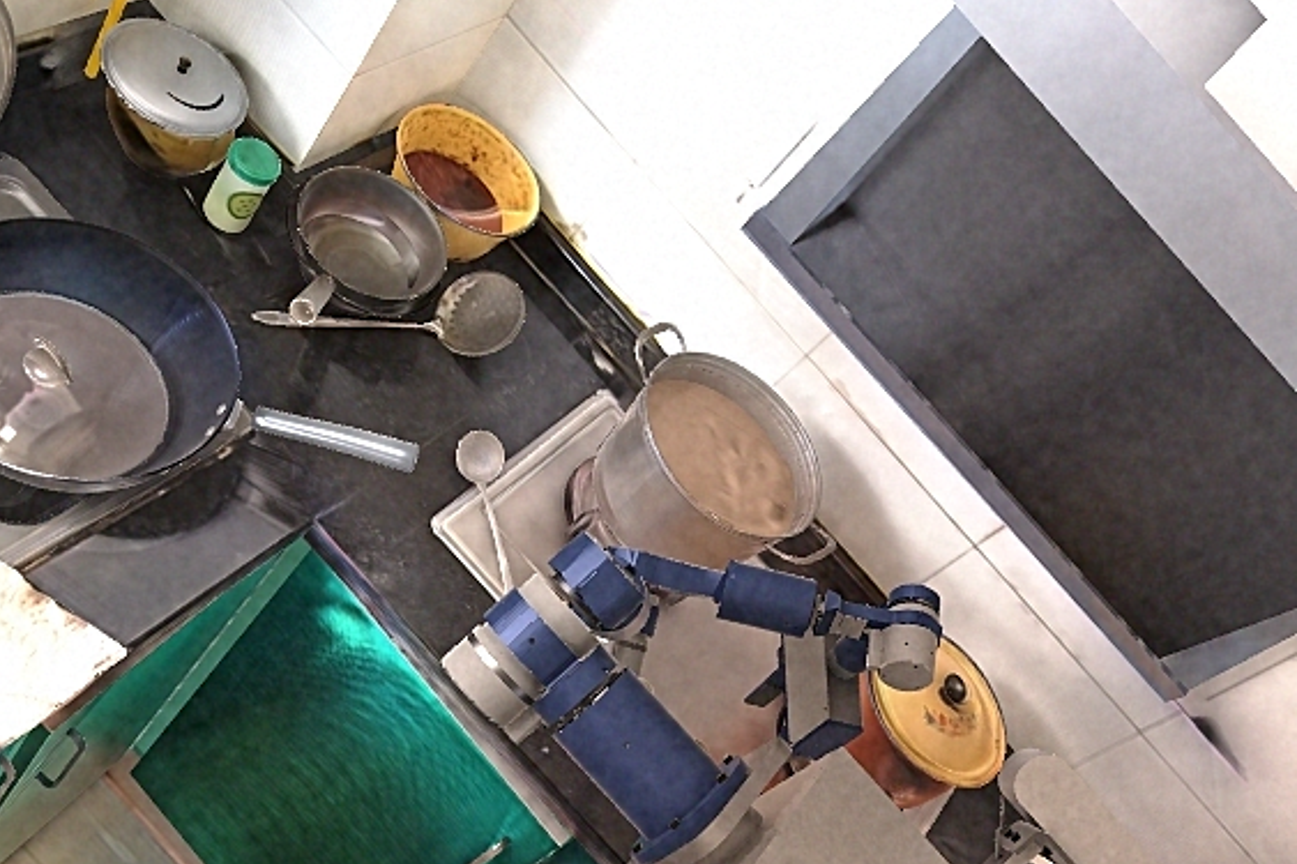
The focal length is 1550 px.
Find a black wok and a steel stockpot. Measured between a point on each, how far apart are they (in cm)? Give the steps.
Black wok: at (213, 385), depth ≈ 166.2 cm
Steel stockpot: at (666, 459), depth ≈ 181.7 cm
Offset across the image ≈ 50.1 cm
Depth offset = 181.7 − 166.2 = 15.5 cm
Straight-line distance = √(offset across the image² + depth offset²) = √(50.1² + 15.5²) = 52.4 cm
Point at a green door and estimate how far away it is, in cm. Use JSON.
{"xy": [346, 736], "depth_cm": 188.7}
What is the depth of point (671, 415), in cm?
185.8
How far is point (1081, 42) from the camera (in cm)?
134.6
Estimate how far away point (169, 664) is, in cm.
179.7
